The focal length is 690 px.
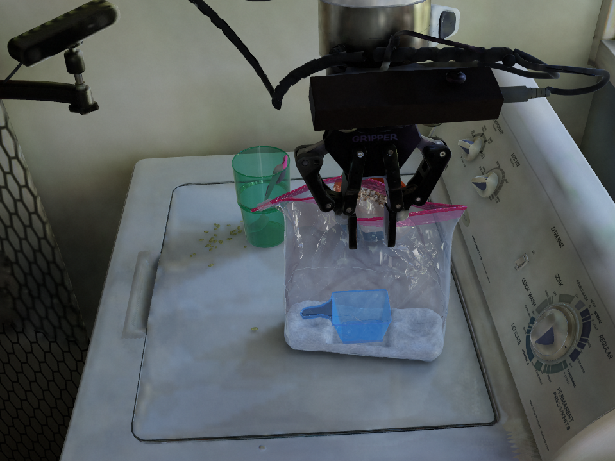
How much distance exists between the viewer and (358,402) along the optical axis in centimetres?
85.1

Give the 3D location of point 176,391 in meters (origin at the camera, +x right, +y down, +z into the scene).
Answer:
(-0.165, 0.203, 0.870)

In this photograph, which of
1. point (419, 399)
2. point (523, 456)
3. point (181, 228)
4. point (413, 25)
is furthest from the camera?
point (181, 228)

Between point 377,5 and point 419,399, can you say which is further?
point 419,399

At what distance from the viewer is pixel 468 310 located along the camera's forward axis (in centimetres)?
96.7

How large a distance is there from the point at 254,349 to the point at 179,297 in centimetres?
15.1

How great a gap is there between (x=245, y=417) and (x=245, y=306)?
0.579 feet

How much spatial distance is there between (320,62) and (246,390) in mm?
489

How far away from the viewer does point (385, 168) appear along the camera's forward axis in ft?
1.948

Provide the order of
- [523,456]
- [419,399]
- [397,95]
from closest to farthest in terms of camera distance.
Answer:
1. [397,95]
2. [523,456]
3. [419,399]

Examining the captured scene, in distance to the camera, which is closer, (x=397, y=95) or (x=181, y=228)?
(x=397, y=95)

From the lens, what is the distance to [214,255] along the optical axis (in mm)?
1052

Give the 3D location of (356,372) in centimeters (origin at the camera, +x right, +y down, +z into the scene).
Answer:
(6.2, 18.0, 88.2)

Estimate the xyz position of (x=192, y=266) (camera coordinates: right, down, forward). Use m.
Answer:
(-0.175, 0.054, 1.038)

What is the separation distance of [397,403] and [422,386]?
4.2cm

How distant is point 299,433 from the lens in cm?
82.4

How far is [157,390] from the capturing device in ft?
2.865

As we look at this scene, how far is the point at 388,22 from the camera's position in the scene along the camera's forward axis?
50.0 centimetres

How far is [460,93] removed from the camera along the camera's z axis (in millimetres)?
480

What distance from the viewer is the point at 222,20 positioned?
58.4cm

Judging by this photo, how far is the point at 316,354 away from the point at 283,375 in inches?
2.05

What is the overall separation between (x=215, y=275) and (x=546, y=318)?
469 millimetres

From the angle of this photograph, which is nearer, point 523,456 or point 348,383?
point 523,456
